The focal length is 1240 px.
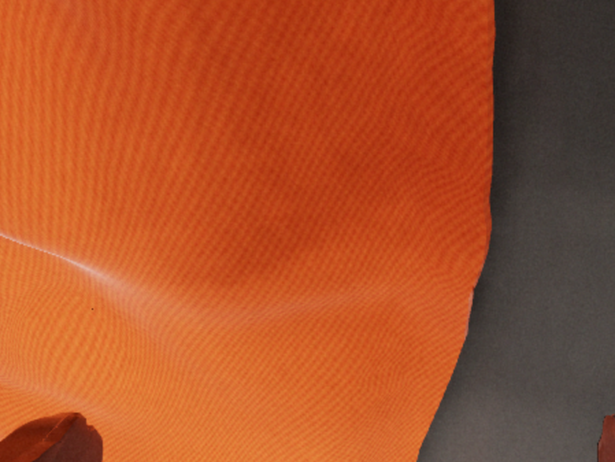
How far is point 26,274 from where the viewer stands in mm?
201

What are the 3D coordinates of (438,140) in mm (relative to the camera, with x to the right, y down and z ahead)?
(15, -10, 143)

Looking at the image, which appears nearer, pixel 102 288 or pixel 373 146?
pixel 373 146

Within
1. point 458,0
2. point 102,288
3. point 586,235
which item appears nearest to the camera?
point 458,0

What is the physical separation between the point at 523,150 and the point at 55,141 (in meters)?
0.061

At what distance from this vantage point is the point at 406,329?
189mm

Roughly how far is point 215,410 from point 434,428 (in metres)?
0.041

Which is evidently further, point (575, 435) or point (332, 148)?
point (575, 435)

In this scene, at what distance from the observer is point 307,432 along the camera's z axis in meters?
0.208

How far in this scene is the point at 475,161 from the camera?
0.470 feet

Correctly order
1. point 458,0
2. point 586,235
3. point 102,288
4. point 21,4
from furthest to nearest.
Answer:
point 102,288, point 586,235, point 21,4, point 458,0

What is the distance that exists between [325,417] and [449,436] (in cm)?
3.1

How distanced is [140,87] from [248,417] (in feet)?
0.282

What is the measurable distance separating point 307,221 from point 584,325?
0.050 metres

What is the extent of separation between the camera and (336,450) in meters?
0.212

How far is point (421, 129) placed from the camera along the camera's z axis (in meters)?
0.144

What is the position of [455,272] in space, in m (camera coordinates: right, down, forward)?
(0.020, 0.005, 0.165)

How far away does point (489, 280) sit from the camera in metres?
0.186

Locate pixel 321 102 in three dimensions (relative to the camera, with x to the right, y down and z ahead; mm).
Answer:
(2, -15, 143)

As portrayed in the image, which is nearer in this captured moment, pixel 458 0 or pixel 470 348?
pixel 458 0

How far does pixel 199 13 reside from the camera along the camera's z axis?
0.421 ft

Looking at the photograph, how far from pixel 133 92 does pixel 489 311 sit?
0.075 metres

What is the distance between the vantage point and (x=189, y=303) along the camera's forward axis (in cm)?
17.5
